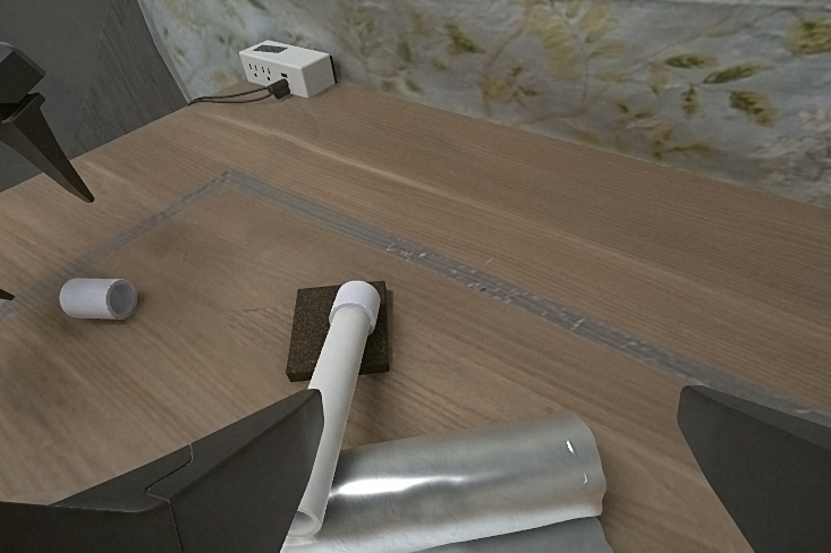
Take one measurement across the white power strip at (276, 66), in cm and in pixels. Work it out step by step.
Physical span: about 15.1 cm
Edges: (240, 58), (336, 80)
Span in pixels = sqrt((336 - 240)^2 + (80 - 58)^2) = 98 px
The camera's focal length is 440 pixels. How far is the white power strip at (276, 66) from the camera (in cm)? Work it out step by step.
Depth = focal length * physical span / span in pixels = 440 * 15.1 / 98 = 67.8 cm
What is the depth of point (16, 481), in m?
0.287
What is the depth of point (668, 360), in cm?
32.6
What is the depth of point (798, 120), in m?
0.391
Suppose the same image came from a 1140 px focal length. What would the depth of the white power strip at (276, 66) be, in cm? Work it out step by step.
Depth = focal length * physical span / span in pixels = 1140 * 15.1 / 98 = 175.7 cm
